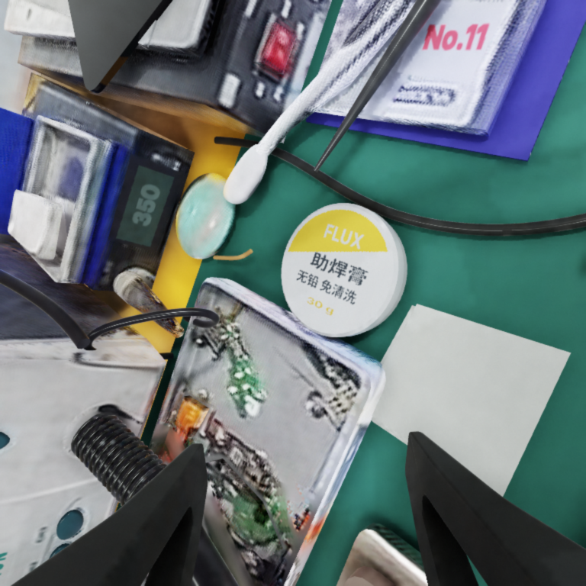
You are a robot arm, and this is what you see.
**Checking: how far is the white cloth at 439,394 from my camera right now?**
approx. 13.4 centimetres

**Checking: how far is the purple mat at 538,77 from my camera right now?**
approx. 12.3 centimetres

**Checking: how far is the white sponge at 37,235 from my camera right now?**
approx. 18.9 centimetres

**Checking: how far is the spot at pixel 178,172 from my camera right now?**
approx. 21.8 centimetres

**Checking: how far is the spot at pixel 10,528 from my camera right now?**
approx. 16.4 centimetres

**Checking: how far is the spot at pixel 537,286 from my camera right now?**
approx. 12.2 centimetres

